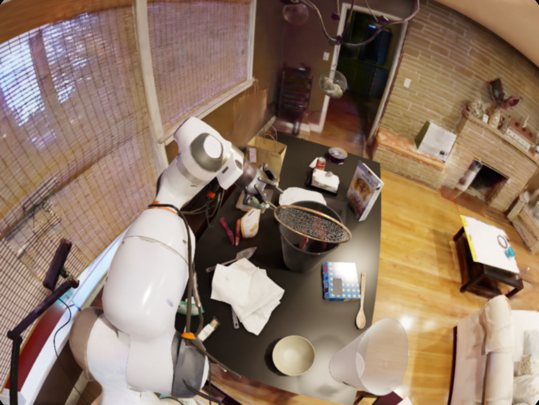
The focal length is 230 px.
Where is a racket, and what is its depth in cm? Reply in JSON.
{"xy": [300, 246], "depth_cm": 112.5}
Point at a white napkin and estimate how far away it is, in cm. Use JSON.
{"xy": [230, 294], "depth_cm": 92.1}
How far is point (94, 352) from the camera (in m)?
0.192
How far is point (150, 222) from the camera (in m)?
0.275
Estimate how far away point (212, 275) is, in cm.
101.7
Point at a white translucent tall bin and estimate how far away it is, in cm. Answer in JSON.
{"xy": [386, 348], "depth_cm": 64.2}
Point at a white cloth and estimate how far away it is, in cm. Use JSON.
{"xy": [255, 321], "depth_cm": 86.8}
